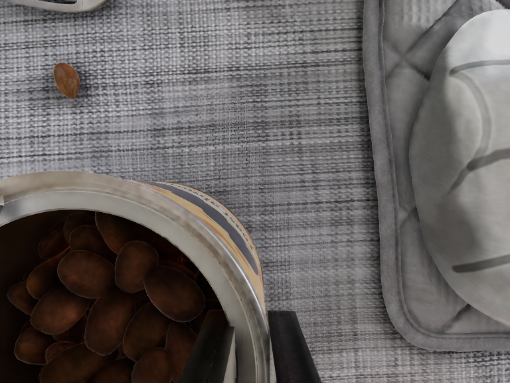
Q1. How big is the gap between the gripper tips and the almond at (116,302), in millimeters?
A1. 43 millimeters

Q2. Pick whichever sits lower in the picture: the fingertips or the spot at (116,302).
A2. the fingertips

